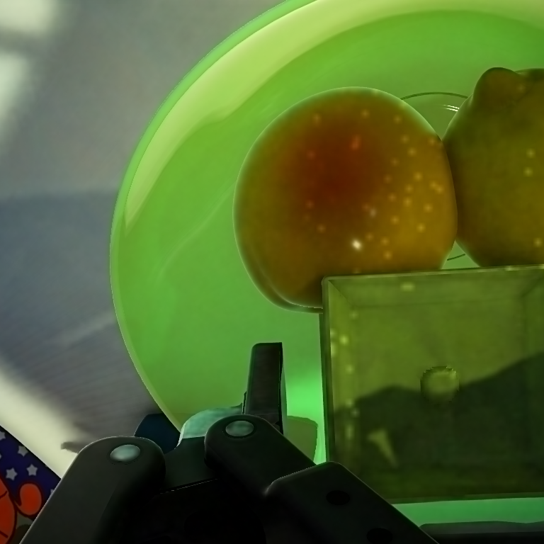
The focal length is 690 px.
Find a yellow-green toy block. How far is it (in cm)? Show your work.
Position in the image: (445, 392)
Endpoints: (437, 269), (449, 500)
Size in the image = √((449 − 437)² + (500 − 269)²) = 231 px
True size ≈ 5.2 cm
Depth = focal length × true size / size in the image = 690 × 5.2 / 231 = 15.5 cm
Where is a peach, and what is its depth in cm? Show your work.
Position in the image: (349, 150)
Endpoints: (234, 235), (446, 155)
Size in the image = √((446 − 234)² + (235 − 155)²) = 227 px
True size ≈ 5.8 cm
Depth = focal length × true size / size in the image = 690 × 5.8 / 227 = 17.6 cm
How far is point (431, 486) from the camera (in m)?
0.16
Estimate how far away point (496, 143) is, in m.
0.16
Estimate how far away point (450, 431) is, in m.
0.16
